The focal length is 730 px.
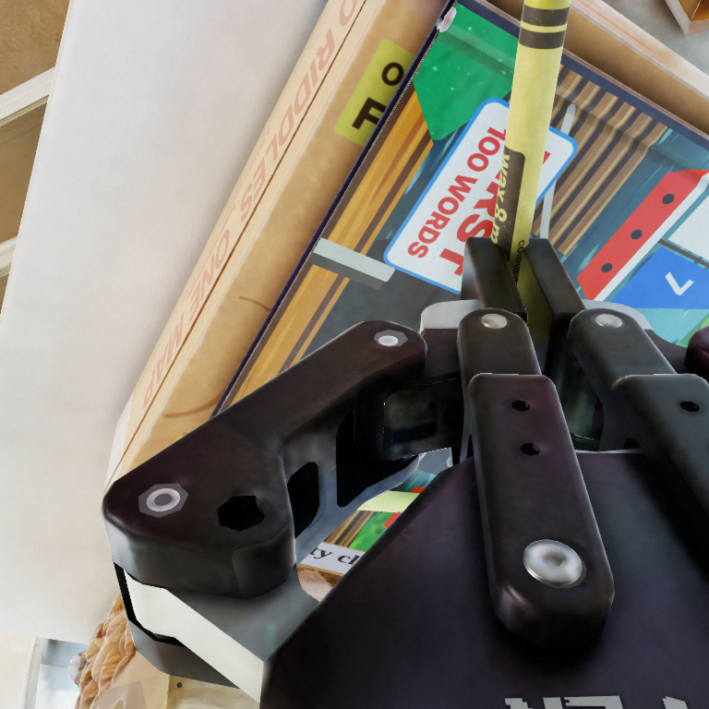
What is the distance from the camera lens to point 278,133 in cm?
22.7

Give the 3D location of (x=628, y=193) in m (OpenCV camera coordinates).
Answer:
(0.077, -0.045, 0.204)

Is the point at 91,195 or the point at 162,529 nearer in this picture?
the point at 162,529

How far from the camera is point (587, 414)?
0.13m

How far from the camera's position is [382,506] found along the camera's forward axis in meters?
0.28

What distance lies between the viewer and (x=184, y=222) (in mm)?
272

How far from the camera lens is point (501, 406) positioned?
0.10 metres

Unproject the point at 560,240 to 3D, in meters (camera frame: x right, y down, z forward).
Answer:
(0.061, -0.034, 0.213)

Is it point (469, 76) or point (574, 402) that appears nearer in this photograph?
point (574, 402)

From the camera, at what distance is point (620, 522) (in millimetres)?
87

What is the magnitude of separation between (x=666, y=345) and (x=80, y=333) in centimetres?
24.4

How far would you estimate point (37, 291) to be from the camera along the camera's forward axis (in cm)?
28.7

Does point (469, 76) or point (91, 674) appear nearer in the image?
point (469, 76)

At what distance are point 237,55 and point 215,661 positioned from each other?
200 millimetres

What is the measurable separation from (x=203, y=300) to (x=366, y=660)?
19.2 cm

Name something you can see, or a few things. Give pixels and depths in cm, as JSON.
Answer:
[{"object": "yellow green crayon", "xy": [538, 96], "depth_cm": 13.5}]

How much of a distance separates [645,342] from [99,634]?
393mm

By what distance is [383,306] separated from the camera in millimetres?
224
